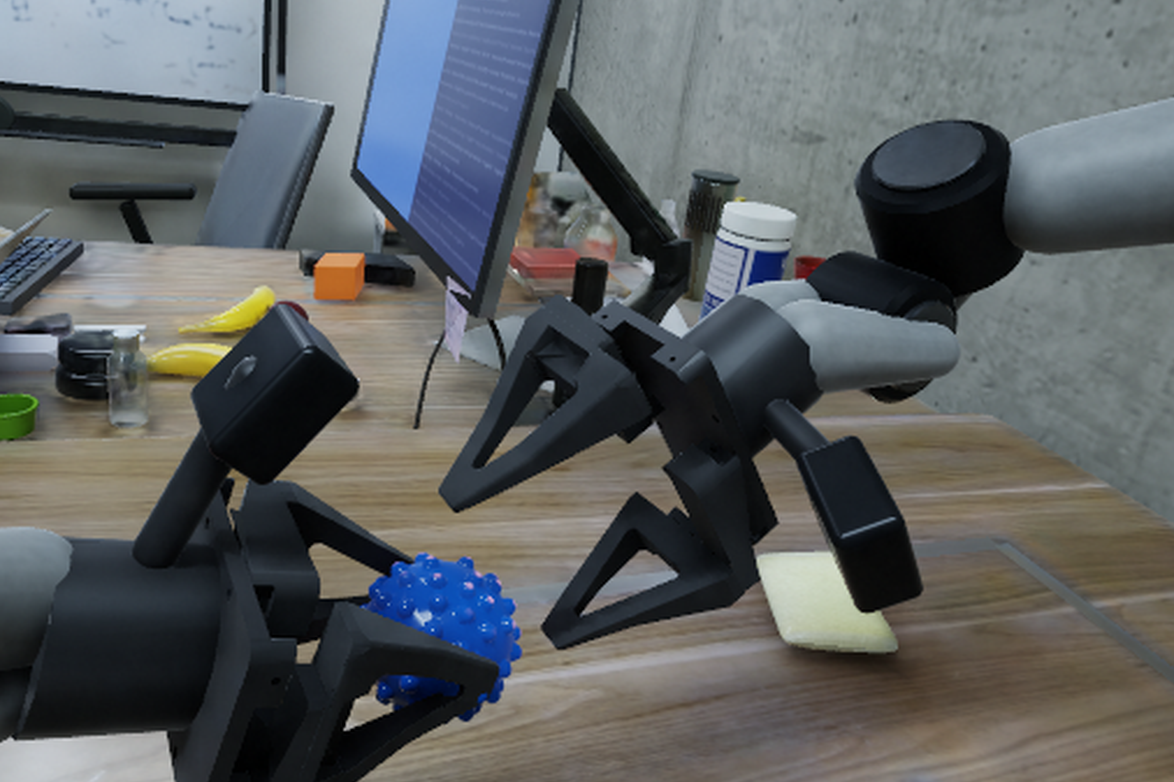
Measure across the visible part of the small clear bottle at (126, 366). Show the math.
Real span ≈ 9.6 cm
Edges: (125, 329), (130, 426)
Span in pixels = sqrt((130 - 125)^2 + (426 - 329)^2) = 97 px
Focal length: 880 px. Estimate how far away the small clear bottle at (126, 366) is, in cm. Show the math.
Distance = focal length * real span / span in pixels = 880 * 9.6 / 97 = 87.1 cm
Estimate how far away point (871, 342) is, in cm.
35.2
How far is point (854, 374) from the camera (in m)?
0.353
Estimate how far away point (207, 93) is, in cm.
204.3
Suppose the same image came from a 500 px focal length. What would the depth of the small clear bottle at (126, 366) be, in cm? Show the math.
Distance = focal length * real span / span in pixels = 500 * 9.6 / 97 = 49.5 cm
